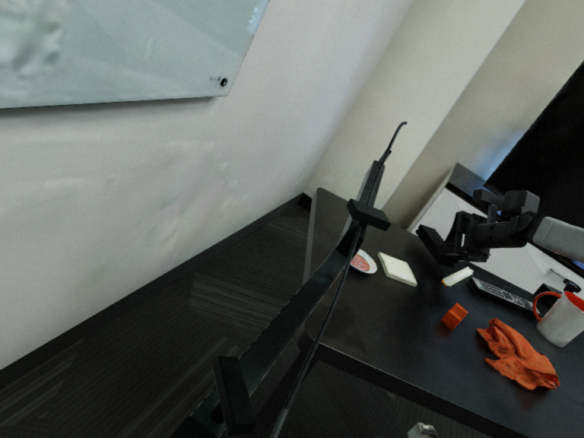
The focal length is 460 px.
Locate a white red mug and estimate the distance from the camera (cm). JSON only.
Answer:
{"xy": [566, 309], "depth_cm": 106.3}

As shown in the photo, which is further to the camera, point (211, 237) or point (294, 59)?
point (211, 237)

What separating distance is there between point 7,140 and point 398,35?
7.401 ft

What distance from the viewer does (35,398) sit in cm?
127.0

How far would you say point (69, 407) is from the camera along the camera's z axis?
1295 millimetres

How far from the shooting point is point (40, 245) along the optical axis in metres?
1.014

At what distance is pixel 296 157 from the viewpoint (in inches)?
93.76

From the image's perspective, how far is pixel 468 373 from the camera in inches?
32.03

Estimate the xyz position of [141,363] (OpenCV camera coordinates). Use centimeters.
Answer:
(-50.3, 48.3, 151.9)

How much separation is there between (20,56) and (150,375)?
1134 millimetres

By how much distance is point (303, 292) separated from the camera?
400 mm

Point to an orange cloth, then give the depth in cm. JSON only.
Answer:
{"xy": [517, 361], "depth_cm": 89.4}

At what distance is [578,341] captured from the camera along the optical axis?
1.180m

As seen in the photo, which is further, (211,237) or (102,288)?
(211,237)

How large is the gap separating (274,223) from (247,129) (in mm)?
1172

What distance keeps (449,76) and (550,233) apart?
187.8 centimetres

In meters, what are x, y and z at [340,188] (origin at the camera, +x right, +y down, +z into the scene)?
(0.310, -0.193, 2.926)

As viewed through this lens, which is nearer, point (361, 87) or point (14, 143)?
point (14, 143)

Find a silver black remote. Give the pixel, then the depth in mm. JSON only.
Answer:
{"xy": [476, 287], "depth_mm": 1113}

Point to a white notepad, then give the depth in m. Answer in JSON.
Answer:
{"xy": [389, 265], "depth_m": 1.003}

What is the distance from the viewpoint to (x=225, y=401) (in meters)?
0.244
